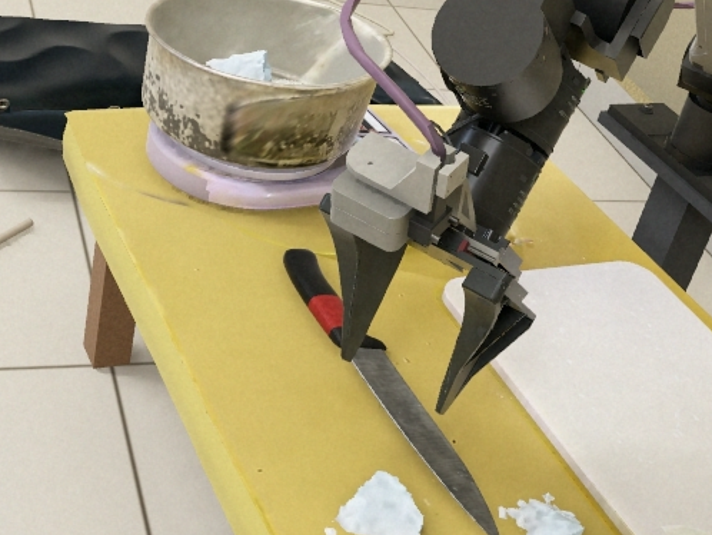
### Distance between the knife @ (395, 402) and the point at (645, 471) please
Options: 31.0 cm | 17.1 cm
17.1 cm

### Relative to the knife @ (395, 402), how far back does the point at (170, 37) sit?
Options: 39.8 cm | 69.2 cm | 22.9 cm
22.9 cm

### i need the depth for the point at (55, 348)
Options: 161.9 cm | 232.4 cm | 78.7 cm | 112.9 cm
112.9 cm

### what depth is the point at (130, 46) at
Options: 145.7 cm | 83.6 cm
145.7 cm

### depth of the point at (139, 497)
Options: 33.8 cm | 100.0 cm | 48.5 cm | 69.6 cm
100.0 cm

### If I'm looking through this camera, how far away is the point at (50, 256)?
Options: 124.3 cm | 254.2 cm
124.3 cm

